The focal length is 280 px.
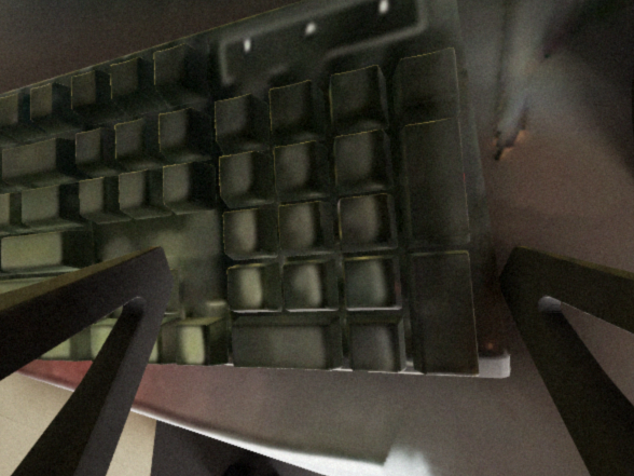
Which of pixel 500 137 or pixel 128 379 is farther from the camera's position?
pixel 500 137

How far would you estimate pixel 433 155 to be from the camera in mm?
80

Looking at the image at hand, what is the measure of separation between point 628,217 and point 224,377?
0.16 metres

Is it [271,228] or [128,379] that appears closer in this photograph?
[128,379]

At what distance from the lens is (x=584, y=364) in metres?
0.07

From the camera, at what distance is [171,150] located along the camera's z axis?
10.0 cm

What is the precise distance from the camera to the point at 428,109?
0.08m

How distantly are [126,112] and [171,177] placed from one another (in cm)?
4.0

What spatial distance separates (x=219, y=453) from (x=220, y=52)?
2.852 feet

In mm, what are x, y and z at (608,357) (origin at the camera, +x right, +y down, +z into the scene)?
(91, 37, 92)

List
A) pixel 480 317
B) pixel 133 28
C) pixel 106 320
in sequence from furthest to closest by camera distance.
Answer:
pixel 133 28 → pixel 106 320 → pixel 480 317

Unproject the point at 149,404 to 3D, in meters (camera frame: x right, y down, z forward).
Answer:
(-0.079, 0.078, 0.131)

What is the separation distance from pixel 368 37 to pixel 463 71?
0.03m

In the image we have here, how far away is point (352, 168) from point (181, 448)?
923mm

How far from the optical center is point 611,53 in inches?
3.72

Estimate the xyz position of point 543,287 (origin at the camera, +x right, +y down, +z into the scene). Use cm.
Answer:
(5.6, 1.2, 7.2)

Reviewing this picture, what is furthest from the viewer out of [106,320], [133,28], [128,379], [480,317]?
[133,28]

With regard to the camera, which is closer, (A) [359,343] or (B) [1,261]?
(A) [359,343]

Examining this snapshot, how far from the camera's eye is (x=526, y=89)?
0.327 ft

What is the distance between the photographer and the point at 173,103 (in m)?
0.11

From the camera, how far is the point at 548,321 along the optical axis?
0.238ft

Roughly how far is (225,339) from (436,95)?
0.10 meters

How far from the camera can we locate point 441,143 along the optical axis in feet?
0.26
